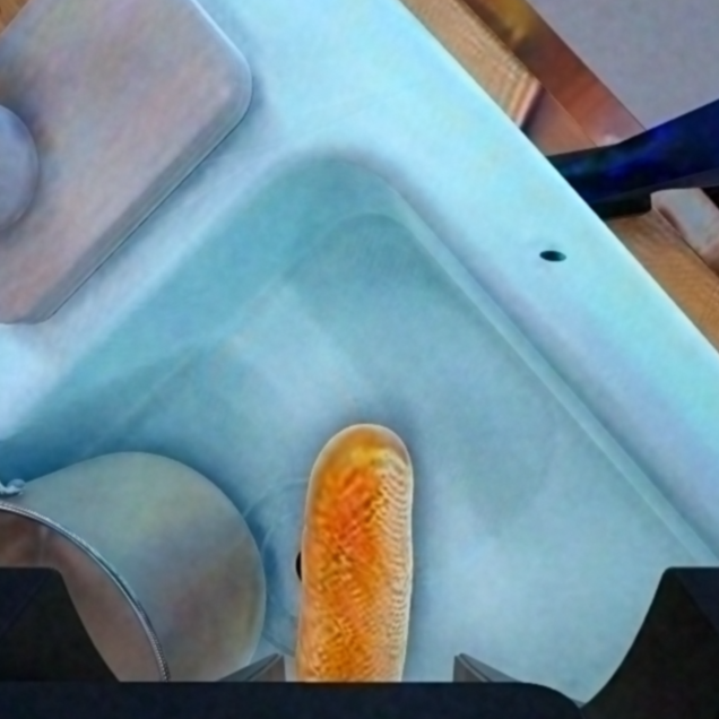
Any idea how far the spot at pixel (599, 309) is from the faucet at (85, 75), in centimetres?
Approx. 12.0 cm
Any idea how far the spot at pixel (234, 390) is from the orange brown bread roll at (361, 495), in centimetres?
Approx. 6.1 cm
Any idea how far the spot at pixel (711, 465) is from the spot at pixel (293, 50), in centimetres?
Approx. 12.0 cm
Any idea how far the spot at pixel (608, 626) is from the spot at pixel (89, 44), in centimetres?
Approx. 20.4 cm
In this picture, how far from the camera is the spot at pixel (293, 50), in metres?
Approx. 0.129 m
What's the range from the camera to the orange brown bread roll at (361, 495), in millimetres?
Approx. 166 mm
